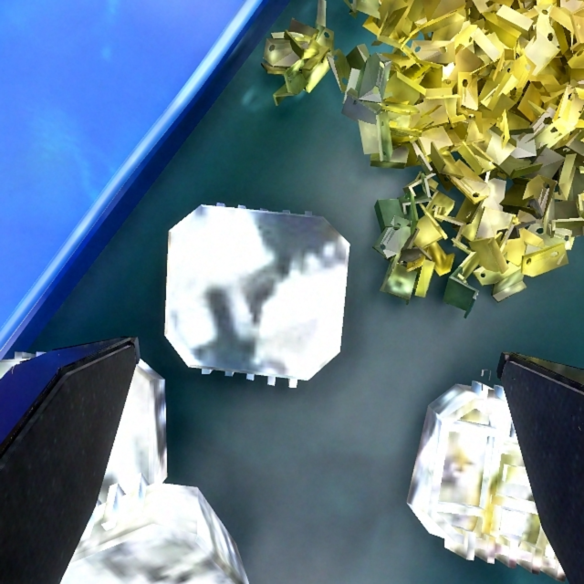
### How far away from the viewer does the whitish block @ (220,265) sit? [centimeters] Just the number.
13.2

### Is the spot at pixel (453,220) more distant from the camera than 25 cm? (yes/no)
No

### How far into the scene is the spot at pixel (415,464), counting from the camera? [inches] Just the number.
5.6

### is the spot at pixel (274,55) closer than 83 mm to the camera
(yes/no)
No

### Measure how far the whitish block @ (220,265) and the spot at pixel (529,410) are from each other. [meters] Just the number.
0.078

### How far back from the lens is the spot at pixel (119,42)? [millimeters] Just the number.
121

